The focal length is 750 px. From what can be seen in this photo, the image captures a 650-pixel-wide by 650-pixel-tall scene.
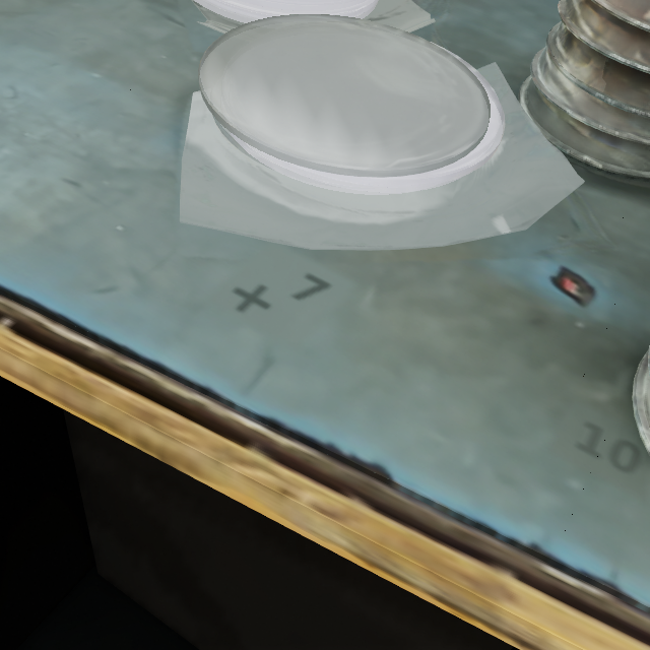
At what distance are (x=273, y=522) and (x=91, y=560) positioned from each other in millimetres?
446

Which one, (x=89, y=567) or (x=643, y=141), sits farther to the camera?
(x=89, y=567)

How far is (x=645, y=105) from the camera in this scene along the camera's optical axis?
0.238 metres

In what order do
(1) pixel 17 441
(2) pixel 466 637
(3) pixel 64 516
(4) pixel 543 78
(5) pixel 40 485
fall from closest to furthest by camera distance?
(4) pixel 543 78 < (2) pixel 466 637 < (1) pixel 17 441 < (5) pixel 40 485 < (3) pixel 64 516

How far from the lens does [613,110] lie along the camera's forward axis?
244mm

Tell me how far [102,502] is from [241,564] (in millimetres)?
190

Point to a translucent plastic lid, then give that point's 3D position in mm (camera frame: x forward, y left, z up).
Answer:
(408, 120), at (211, -24, 58)

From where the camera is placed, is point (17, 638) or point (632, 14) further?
point (17, 638)

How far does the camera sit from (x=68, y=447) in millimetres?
743

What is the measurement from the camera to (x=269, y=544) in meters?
0.610

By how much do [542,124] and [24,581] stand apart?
2.468ft

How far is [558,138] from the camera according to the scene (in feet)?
0.855

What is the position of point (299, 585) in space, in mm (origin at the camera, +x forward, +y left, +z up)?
(625, 22, -218)

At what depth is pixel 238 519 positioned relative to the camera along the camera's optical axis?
0.614 m

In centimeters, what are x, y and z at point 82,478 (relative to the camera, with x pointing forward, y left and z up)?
(76.2, 24.6, -15.7)

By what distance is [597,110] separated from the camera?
24.7cm

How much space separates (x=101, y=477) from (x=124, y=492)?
0.031 meters

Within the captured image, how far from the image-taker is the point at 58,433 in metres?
0.714
